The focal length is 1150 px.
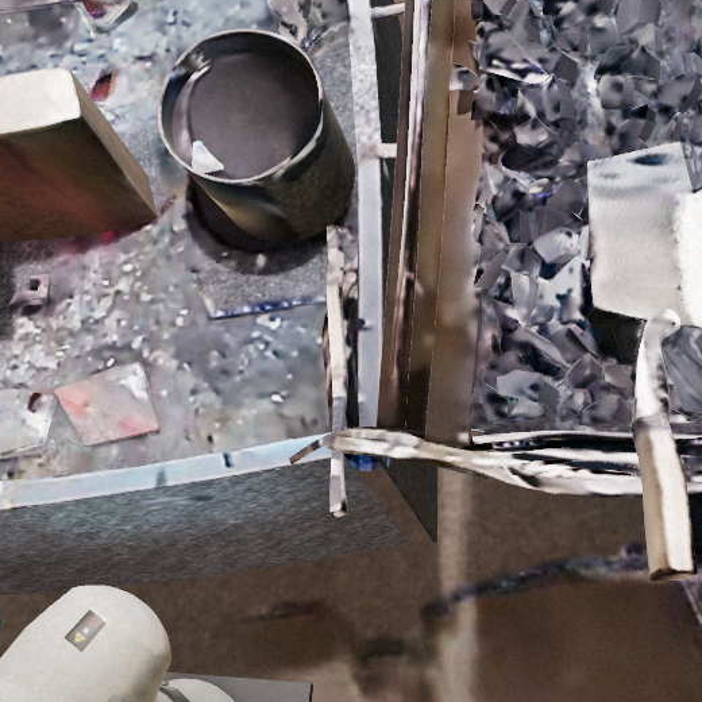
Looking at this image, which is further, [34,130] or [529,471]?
[34,130]

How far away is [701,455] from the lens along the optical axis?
1145 millimetres

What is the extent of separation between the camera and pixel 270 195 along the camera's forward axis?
1405mm

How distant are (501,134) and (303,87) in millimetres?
302

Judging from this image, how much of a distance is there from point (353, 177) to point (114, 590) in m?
0.791

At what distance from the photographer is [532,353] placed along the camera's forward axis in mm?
1192

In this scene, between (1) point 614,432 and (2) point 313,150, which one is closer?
(1) point 614,432

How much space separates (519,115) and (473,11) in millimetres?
124

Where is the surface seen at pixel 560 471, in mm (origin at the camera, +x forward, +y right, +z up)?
(1168, 216, -124)

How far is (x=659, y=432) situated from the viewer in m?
1.042

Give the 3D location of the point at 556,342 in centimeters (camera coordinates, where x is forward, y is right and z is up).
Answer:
(117.9, 21.2, 0.9)

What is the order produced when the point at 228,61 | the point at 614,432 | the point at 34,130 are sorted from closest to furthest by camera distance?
the point at 614,432 < the point at 34,130 < the point at 228,61

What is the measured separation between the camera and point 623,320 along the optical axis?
45.08 inches

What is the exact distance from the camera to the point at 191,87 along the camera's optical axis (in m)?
1.463

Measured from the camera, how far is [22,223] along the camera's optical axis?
1570 mm

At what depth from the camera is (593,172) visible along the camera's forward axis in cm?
117.8

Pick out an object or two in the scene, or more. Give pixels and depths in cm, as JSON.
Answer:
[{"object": "thick brown block", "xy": [93, 185], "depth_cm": 148.7}, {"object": "shovel", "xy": [671, 259], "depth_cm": 116.5}, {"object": "dark metal pot", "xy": [276, 149], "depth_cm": 140.8}]

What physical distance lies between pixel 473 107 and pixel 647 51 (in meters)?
0.189
